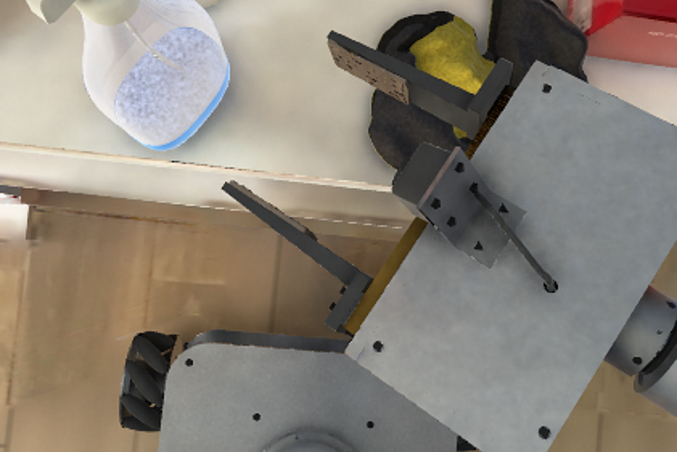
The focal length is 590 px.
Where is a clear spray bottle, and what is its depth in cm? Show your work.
Location: (172, 92)
Endpoints: (93, 102), (217, 28)
Apparent size = sqrt((217 - 93)**2 + (102 - 28)**2) = 144 px
Real size ~ 8.8 cm
Distance from the camera = focal length * real size / apparent size = 590 * 8.8 / 144 = 36.1 cm
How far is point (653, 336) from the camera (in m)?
0.222
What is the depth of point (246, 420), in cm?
95.6
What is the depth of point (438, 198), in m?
0.217
